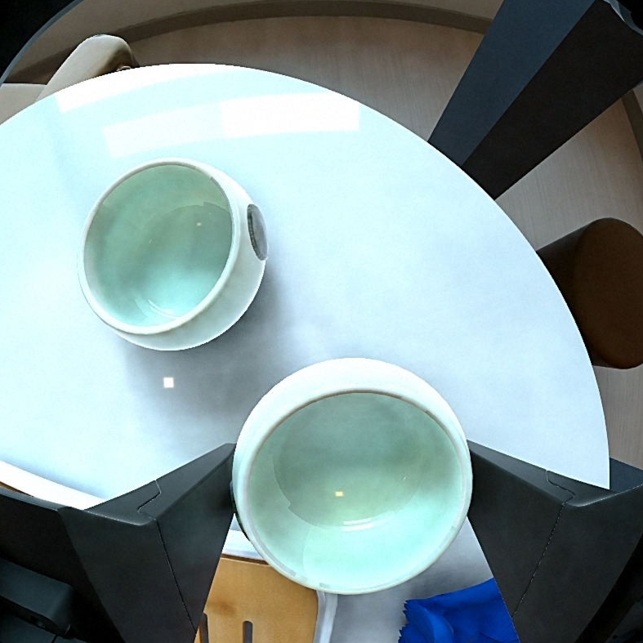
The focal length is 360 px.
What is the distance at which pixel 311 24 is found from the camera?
3.126ft

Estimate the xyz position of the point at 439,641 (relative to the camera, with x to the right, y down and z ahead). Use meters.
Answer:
(0.047, 0.122, 0.095)

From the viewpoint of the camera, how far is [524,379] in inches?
5.44

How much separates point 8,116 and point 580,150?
1.62 m

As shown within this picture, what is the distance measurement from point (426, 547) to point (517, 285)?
0.11 meters

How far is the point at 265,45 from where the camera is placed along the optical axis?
3.098 ft

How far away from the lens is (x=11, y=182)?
14.3cm

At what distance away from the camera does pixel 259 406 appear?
8.8 cm

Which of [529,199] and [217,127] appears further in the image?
[529,199]

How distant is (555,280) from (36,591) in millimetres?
740

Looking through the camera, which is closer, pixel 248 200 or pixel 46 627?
pixel 46 627

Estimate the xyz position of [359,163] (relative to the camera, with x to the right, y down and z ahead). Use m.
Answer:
(0.016, -0.067, 0.143)

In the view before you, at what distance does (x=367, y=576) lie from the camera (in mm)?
83

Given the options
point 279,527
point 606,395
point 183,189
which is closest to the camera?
point 279,527

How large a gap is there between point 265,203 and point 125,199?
0.184ft

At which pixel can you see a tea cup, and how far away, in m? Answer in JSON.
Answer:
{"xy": [349, 464], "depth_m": 0.113}

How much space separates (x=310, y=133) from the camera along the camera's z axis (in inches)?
5.68

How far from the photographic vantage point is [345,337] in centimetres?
13.8
